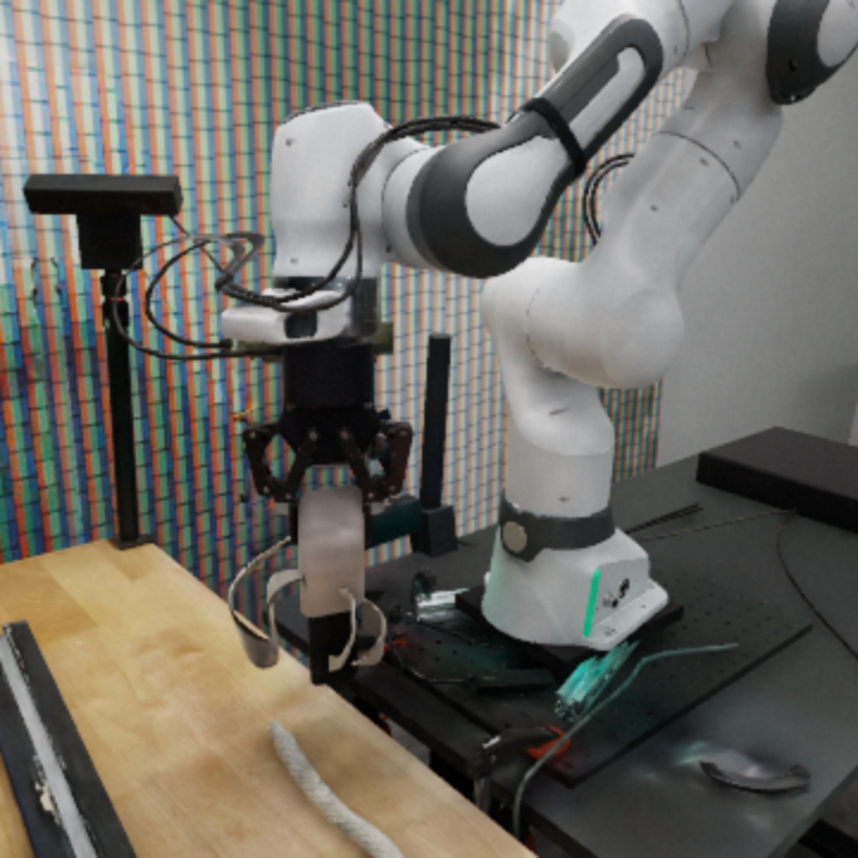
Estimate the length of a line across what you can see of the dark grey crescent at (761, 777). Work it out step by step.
True span: about 8.9 cm
Endpoints: (708, 776), (809, 779)
Span in pixels = sqrt((809 - 708)^2 + (779 - 776)^2) = 101 px
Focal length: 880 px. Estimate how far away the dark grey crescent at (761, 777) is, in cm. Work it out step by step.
Depth = focal length * true span / span in pixels = 880 * 8.9 / 101 = 77.5 cm
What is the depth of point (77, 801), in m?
0.73
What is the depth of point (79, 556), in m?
1.19
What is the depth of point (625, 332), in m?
0.77
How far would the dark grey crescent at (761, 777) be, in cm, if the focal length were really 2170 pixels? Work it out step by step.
Depth = focal length * true span / span in pixels = 2170 * 8.9 / 101 = 191.2 cm
